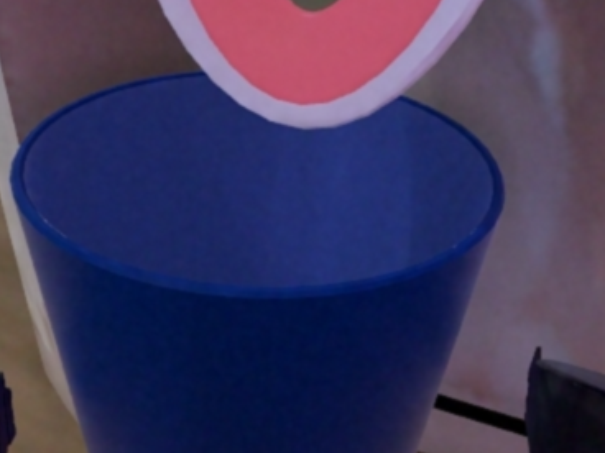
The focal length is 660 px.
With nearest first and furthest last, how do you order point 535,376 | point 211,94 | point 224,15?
point 224,15 → point 535,376 → point 211,94

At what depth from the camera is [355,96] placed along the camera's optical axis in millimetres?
76

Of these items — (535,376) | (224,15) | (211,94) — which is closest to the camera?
(224,15)

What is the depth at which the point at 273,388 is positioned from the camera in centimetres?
8.3

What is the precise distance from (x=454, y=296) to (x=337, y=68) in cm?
3.5

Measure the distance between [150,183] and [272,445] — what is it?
6.6cm

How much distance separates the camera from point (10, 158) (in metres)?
0.144

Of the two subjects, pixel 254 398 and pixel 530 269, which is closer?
pixel 254 398

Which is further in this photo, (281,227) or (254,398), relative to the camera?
(281,227)

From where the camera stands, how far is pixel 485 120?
0.433 feet

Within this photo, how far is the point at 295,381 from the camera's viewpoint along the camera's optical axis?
3.25 inches

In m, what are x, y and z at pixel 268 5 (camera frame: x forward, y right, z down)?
(0.079, -0.004, -0.027)

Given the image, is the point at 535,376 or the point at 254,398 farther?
the point at 535,376

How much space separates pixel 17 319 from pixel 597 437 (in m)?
0.199

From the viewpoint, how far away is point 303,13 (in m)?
0.078

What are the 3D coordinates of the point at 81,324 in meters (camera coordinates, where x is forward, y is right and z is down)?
(0.086, -0.029, 0.013)

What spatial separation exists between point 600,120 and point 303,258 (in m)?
0.069

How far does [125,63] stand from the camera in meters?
0.142

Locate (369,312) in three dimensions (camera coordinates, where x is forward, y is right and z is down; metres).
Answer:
(0.078, 0.008, 0.010)

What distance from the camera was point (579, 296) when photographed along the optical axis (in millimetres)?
145

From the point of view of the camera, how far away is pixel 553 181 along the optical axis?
0.134m

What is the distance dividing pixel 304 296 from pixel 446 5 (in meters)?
0.035

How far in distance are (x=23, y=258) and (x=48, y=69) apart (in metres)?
0.058
